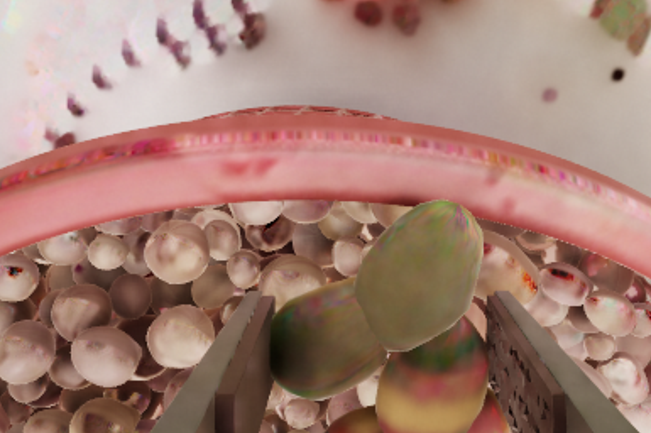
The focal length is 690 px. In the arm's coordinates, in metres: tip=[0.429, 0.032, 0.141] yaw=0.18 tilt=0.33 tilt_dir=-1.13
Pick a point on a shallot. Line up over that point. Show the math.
Shallot: pixel (105, 356)
Spot straight below the gripper: (346, 158)
Gap right in the picture ≈ -0.086 m
Gap up in the picture ≈ -0.052 m
Picture right, in the arm's axes = (cos(yaw), sin(yaw)) = (cos(0.18), sin(0.18)) = (0.984, 0.179)
Picture up, in the arm's axes = (-sin(yaw), cos(yaw)) = (-0.179, 0.984)
Move = gap right × picture right + gap up × picture up = -0.086 × (0.984, 0.179) + (-0.052) × (-0.179, 0.984) = (-0.075, -0.067) m
Target = tip + move = (0.429, 0.032) + (-0.075, -0.067) = (0.354, -0.035) m
Distance to move = √((-0.075)² + (-0.067)²) = 0.101 m
Already lined up (within 0.02 m)? 0.101 ≥ 0.02, so no
